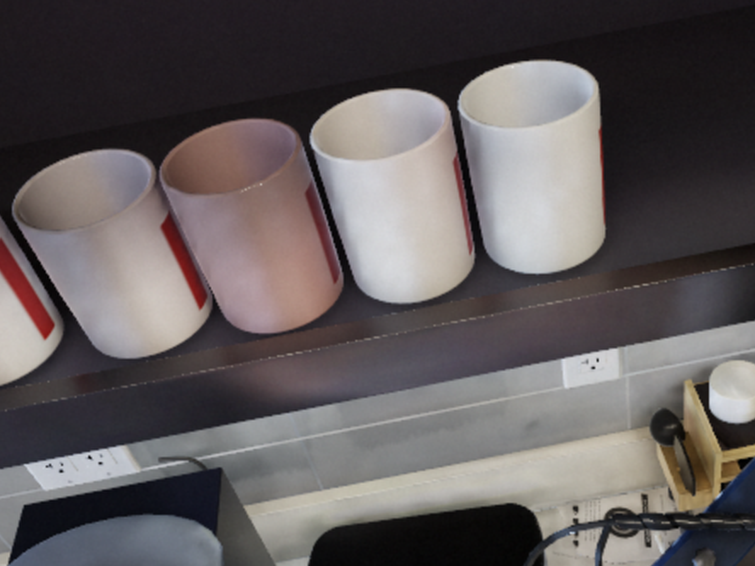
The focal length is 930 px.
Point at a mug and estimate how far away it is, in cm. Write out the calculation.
Pixel: (128, 218)
Edges: (67, 158), (163, 351)
Size in the image = sqrt((163 - 67)^2 + (351 - 158)^2) = 216 px
True size: about 12.3 cm
Depth = focal length * true size / size in the image = 930 * 12.3 / 216 = 53.0 cm
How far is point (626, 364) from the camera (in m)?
1.099
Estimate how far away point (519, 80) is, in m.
0.557
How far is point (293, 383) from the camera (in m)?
0.561
